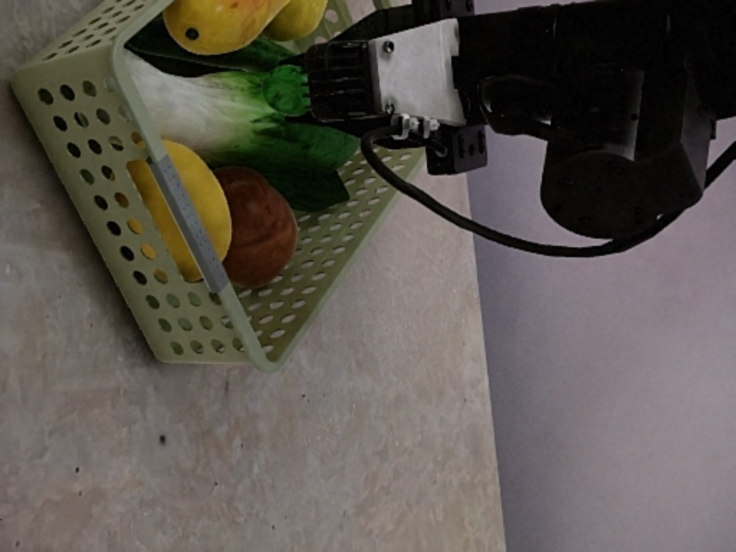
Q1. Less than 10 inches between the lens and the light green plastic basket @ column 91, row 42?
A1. No.

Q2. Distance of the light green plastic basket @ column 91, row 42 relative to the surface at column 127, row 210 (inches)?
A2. 3.6 inches.

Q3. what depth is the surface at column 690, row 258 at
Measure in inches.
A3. 45.5 inches.

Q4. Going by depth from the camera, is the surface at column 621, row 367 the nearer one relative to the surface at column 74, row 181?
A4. No.

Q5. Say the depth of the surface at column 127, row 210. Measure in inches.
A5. 29.1 inches.

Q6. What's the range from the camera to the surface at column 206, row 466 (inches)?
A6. 33.0 inches.

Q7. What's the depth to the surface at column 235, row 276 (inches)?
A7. 32.3 inches.

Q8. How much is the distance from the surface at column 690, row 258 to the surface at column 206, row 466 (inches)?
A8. 20.0 inches.

